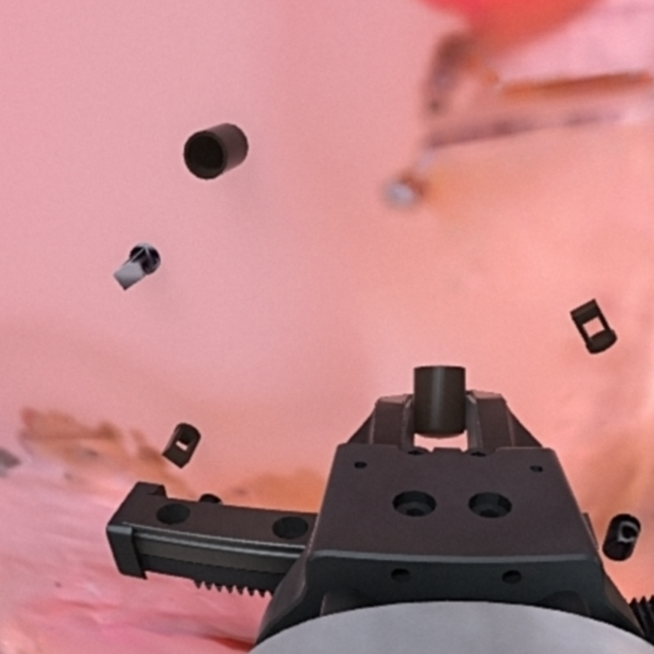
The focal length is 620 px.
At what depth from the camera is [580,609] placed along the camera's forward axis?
0.067m

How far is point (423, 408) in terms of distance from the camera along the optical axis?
0.546 feet

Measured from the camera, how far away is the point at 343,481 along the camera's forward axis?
8.7 cm

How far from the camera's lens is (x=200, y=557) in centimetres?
9.8

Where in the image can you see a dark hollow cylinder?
[436,387]

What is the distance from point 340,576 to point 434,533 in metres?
0.013

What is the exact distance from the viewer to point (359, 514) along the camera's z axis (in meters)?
0.080

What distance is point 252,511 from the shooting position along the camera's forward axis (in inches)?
4.00

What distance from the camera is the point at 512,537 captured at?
73 mm

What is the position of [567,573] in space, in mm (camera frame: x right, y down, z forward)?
(28, 32, 69)

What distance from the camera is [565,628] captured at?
60 mm

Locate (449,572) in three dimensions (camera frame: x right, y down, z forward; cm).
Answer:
(1.4, 3.0, 7.1)

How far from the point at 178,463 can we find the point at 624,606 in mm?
201

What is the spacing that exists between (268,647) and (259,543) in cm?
2.6
